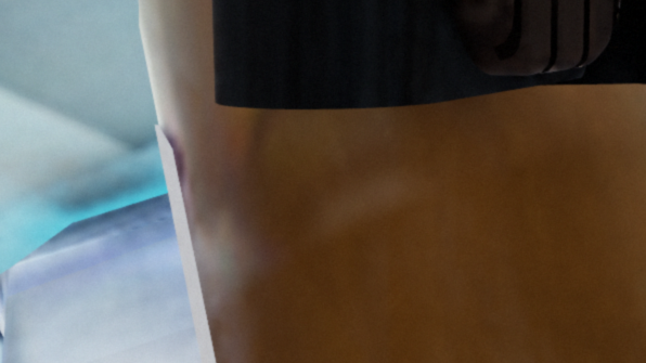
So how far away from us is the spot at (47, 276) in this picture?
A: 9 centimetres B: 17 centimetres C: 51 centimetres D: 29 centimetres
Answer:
D
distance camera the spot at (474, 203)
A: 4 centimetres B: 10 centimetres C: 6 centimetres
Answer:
B
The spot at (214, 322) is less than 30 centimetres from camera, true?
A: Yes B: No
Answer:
A
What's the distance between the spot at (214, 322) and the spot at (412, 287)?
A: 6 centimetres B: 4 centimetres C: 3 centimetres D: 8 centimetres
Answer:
C
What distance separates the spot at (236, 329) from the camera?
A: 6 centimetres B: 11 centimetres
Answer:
B
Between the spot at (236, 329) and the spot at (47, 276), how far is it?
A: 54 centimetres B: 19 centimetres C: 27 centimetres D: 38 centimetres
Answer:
B
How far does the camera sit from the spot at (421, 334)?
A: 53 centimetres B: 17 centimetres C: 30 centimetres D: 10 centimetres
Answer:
D
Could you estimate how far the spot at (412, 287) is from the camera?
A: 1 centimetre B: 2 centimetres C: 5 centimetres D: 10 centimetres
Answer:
D
